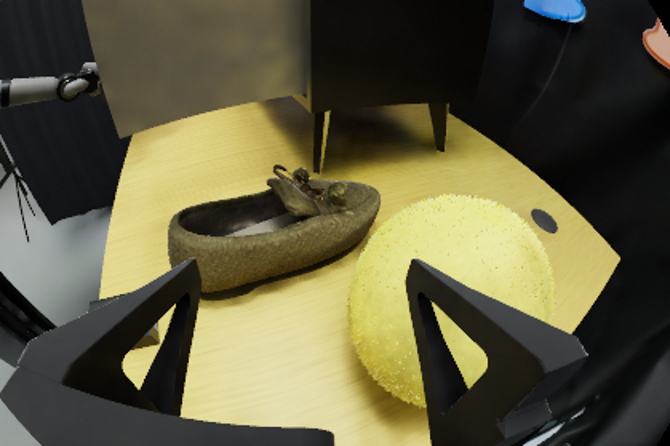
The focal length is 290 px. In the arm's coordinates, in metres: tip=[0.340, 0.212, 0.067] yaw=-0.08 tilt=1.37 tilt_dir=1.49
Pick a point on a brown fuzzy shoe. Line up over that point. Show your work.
Brown fuzzy shoe: pixel (303, 237)
Spot straight below the gripper: (302, 377)
Offset right in the picture ~ 0.001 m
Offset up in the picture ~ 0.111 m
Picture right, in the arm's axes = (cos(yaw), sin(yaw)) = (cos(-0.08), sin(-0.08)) = (0.997, -0.080)
Picture up, in the arm's axes = (-sin(yaw), cos(yaw)) = (0.080, 0.997)
Move = offset right * picture right + offset up * picture up = 0.001 * (0.997, -0.080) + 0.111 * (0.080, 0.997) = (0.010, 0.111) m
Target = tip + move = (0.340, 0.212) + (0.010, 0.111) = (0.350, 0.323) m
Distance to move = sqrt(0.010**2 + 0.111**2) = 0.111 m
Lined up before the move (within 0.02 m)? 0.111 >= 0.02, so no
